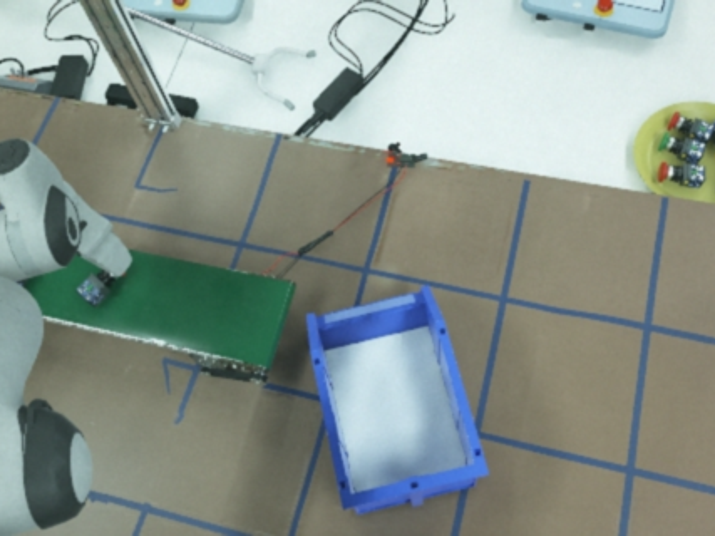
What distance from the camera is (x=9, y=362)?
0.763 meters

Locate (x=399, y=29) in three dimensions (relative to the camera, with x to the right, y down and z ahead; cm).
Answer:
(9.1, -52.1, 172.3)

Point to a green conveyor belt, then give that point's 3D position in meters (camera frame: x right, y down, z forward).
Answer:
[183,298], at (-0.293, 0.052, 1.325)

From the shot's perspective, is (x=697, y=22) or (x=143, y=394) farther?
(x=697, y=22)

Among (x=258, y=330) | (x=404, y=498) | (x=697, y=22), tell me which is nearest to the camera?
(x=404, y=498)

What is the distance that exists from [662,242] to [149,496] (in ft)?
3.137

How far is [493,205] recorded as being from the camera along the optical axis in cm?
142.6

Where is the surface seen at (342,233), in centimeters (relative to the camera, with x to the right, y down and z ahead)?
(-2.7, -6.2, 142.9)

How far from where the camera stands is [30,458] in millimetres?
717

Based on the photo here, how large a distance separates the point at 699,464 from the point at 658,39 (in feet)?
2.955

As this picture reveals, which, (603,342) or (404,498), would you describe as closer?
(404,498)

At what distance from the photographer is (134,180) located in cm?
152.2

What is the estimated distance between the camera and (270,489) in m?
1.243

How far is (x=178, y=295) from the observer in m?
1.328

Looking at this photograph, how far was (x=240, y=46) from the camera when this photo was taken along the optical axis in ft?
5.724

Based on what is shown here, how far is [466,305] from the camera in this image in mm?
1347

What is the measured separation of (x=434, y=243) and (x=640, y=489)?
0.521 meters

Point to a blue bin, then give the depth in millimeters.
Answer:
[329, 335], 1291 millimeters

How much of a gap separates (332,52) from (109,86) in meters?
0.485
